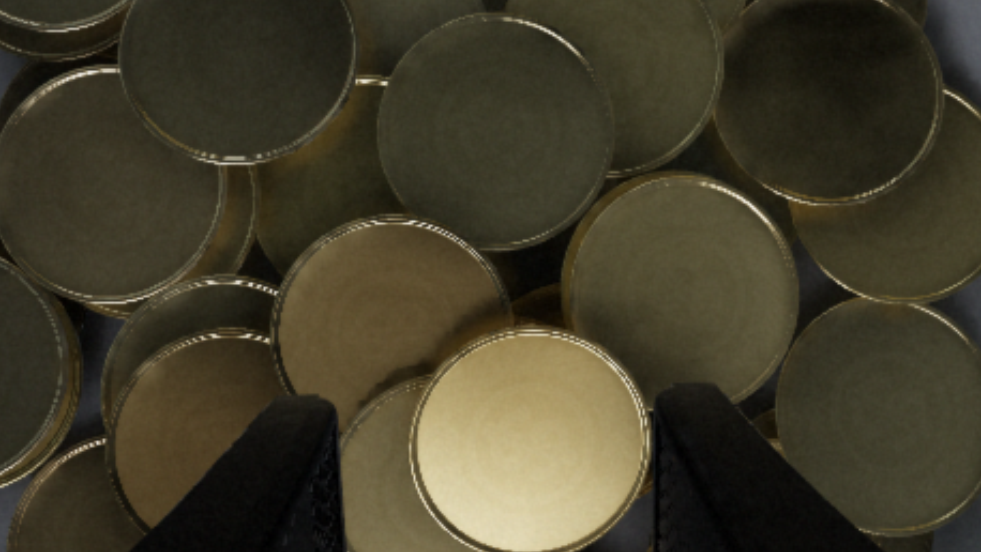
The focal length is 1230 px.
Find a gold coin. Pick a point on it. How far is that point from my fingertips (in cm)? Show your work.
Where the fingertips would meet: pixel (498, 467), depth ≈ 12.0 cm
Gold coin: pixel (566, 448), depth ≈ 17.0 cm
Ahead = object depth − fingertip depth = 17.0 − 12.0 = 5.0 cm
Right of the fingertips ≈ 0.9 cm
Down from the fingertips ≈ 1.2 cm
Total distance = √(ahead² + right² + down²) = √(5.0² + 0.9² + 1.2²) = 5.2 cm
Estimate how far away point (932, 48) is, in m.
0.180
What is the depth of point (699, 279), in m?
0.175
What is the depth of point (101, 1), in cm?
17.6
